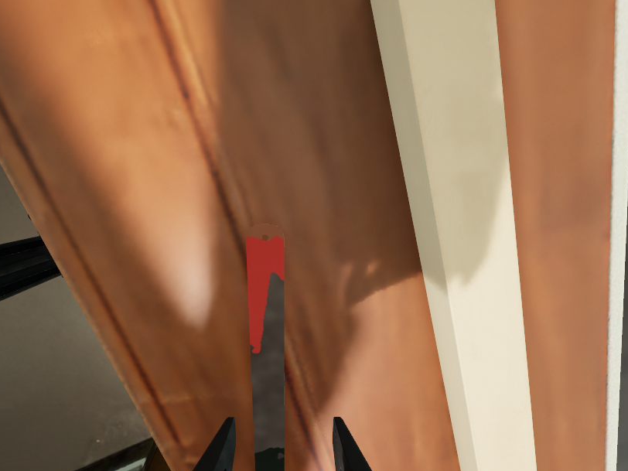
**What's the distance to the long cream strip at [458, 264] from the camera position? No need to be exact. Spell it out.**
twelve centimetres

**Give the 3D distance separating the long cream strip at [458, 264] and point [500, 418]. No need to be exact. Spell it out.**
ten centimetres

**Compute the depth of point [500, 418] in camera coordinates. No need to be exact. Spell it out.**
fourteen centimetres

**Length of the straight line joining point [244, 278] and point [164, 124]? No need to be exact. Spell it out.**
nine centimetres

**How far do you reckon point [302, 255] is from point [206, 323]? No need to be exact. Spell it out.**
seven centimetres

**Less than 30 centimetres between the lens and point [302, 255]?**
yes

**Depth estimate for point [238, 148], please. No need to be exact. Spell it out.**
eleven centimetres

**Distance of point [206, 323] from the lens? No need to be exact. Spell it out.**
fourteen centimetres

